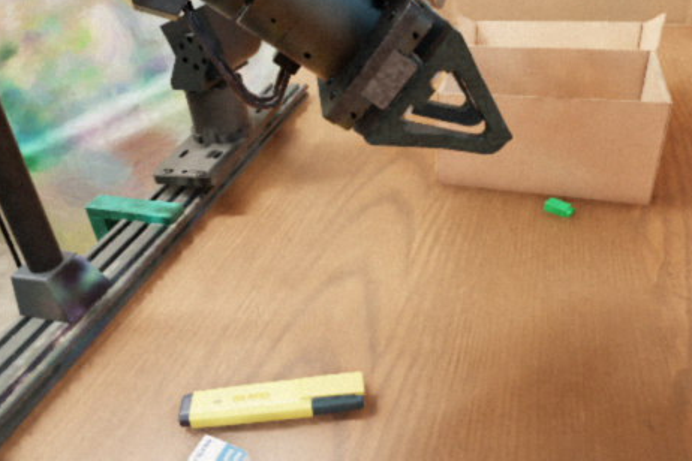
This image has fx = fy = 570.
Operator: narrower than 0.93 centimeters, the yellow highlighter at 276,406?
Robot: No.
Operator: What is the true length of the yellow highlighter at 276,406, not its size in pixels? Tell me briefly.
Robot: It comes to about 7.4 centimeters.
Operator: distance camera the yellow highlighter at 276,406
Tell me briefly.
Robot: I'd estimate 34.5 centimeters.
